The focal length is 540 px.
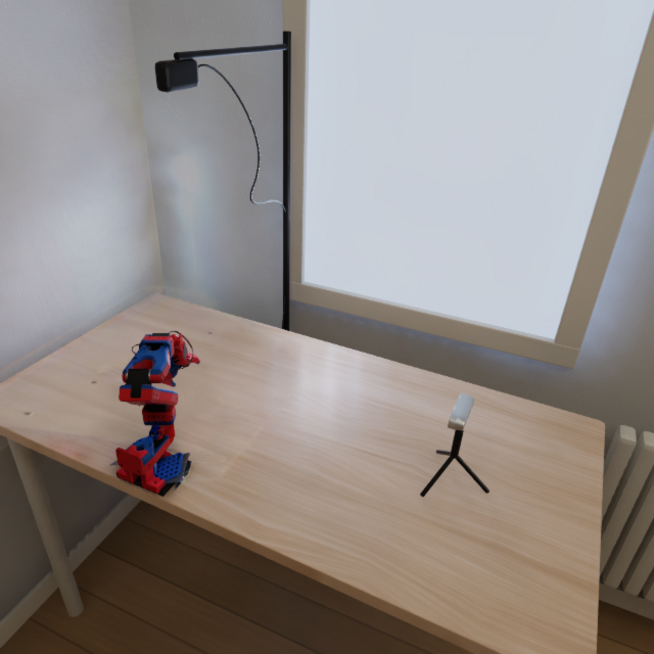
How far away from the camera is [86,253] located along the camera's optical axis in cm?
136.7

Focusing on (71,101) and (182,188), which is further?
(182,188)

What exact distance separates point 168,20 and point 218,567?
4.917 ft

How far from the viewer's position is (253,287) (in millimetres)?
1579

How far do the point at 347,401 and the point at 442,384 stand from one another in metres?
0.230

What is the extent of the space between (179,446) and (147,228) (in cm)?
77.2

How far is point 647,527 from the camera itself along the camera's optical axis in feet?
4.376

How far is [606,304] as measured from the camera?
1.204 metres

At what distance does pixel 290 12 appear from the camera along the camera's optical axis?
1172 mm

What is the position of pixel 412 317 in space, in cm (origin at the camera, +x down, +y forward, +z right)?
(-2.5, 139.5, 22.1)

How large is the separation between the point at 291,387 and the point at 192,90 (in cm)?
78.9

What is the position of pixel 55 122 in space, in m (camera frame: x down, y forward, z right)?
(-0.454, 1.196, -0.601)

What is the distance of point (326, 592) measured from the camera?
1576 millimetres

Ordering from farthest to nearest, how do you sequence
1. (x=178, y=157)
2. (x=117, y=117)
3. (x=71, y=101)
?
(x=178, y=157) → (x=117, y=117) → (x=71, y=101)

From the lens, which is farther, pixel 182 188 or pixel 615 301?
pixel 182 188

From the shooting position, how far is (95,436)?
1038 millimetres

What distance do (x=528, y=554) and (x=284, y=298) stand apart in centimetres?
88.9

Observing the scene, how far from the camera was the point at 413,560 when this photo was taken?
0.833 metres

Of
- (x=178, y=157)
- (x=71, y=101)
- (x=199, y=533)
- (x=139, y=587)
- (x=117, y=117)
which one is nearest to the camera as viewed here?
(x=71, y=101)

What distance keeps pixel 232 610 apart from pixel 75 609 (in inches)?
16.67

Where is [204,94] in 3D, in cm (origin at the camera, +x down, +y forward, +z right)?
(-58.1, 134.8, -30.5)

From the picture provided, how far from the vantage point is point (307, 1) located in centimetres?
115.0

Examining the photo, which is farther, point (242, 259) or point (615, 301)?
point (242, 259)
